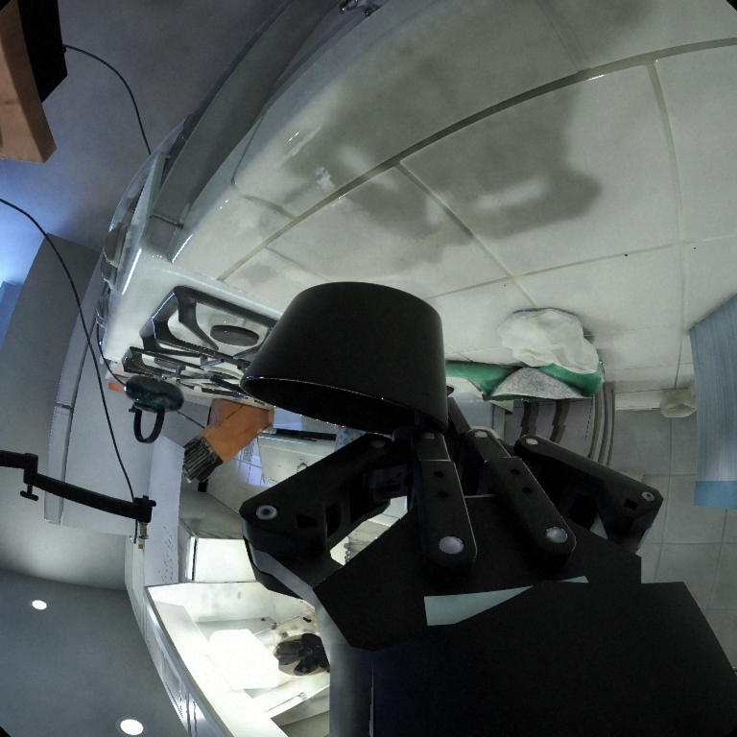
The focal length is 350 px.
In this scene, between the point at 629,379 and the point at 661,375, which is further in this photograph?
the point at 629,379

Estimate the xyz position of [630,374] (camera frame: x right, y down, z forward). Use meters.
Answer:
(0.298, 0.007, 0.327)

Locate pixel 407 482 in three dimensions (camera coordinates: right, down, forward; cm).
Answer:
(1.4, 4.0, 11.9)

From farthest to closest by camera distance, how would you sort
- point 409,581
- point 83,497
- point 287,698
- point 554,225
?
point 287,698, point 83,497, point 554,225, point 409,581

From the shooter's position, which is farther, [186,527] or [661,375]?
[186,527]

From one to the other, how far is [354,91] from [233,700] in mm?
870

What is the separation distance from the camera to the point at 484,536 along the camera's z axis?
3.04 inches

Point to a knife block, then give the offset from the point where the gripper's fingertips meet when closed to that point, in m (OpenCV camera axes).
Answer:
(243,423), offset (-0.462, 0.167, 0.988)

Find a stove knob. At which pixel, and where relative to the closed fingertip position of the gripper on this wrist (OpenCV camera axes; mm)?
(115, 243), offset (-338, -174, 165)

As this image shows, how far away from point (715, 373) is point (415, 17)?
27.2 cm

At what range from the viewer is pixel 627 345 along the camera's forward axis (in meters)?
0.259

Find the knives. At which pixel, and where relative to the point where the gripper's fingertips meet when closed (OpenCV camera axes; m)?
(194, 462), offset (-0.600, 0.283, 0.865)

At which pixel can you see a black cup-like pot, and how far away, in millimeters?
(328, 338), 127 millimeters

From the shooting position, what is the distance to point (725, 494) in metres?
0.133

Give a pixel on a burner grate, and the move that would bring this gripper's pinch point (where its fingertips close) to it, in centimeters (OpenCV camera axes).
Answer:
(161, 332), offset (-28.4, -6.7, 21.2)

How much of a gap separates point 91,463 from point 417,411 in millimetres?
1742

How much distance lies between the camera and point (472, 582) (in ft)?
0.210

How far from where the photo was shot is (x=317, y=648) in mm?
697

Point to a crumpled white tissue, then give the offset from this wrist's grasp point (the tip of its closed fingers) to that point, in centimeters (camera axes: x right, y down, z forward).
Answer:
(562,344), offset (11.9, -4.1, 7.6)

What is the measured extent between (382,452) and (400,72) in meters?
0.126

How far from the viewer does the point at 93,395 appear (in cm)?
126.8

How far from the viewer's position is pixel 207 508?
130.1 centimetres

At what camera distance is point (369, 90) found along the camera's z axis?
3.75 inches
